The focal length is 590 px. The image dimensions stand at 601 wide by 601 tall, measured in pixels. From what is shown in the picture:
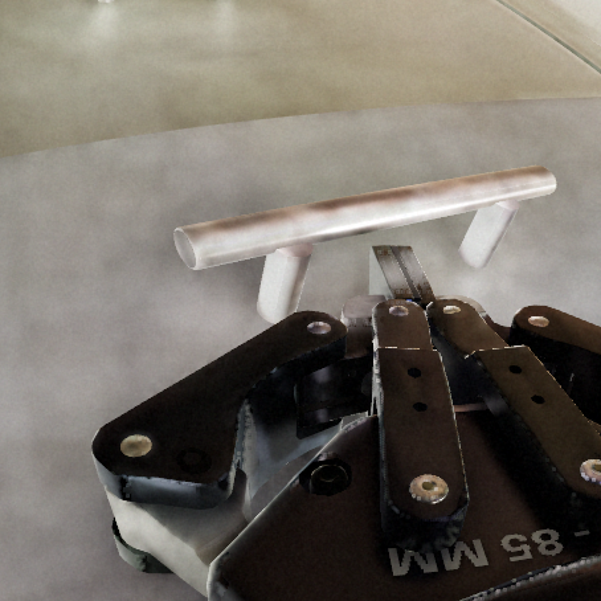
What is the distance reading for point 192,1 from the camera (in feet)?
1.03

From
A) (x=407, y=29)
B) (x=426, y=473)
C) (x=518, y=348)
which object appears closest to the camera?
(x=426, y=473)

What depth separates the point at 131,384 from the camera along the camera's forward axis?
14.5 cm

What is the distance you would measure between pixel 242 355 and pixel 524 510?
58mm

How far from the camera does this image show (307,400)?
122 millimetres

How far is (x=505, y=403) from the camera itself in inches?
3.64

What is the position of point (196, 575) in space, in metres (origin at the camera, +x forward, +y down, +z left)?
(0.082, 0.042, 0.016)

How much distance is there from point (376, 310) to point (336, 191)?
0.10 meters

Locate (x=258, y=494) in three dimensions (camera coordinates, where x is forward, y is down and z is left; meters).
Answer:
(0.133, 0.046, 0.010)

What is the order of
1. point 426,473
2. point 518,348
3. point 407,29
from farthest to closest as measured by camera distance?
point 407,29
point 518,348
point 426,473

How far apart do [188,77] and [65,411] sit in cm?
17.2

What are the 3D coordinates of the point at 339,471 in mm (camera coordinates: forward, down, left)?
(88, 26, -6)

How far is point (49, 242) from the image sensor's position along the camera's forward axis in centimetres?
16.9

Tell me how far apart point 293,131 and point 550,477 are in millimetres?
183

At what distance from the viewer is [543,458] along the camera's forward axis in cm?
8.1

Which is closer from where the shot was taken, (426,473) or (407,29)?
(426,473)

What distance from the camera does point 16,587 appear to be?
0.11 m

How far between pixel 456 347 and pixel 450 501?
0.150ft

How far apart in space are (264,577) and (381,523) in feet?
0.06

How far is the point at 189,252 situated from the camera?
135 mm

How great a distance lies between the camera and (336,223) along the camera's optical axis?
148 mm
